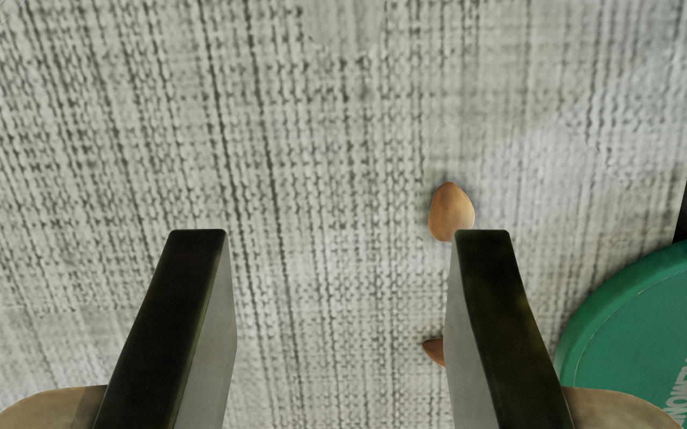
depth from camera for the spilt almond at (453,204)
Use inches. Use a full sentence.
From where the picture was taken, the spilt almond at (453,204) is about 7.3 in away.
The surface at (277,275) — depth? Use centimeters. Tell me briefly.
The depth of the surface at (277,275) is 20.6 cm.
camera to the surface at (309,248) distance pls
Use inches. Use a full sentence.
The distance from the camera to the surface at (309,248) is 7.9 in.
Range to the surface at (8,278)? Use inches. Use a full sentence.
From the viewpoint of this photo, the surface at (8,278) is 8.1 in away.
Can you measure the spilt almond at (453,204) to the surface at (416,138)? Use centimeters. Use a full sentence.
The segment joining the spilt almond at (453,204) and the surface at (416,138) has a length of 1.9 cm.
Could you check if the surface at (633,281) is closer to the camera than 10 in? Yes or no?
yes
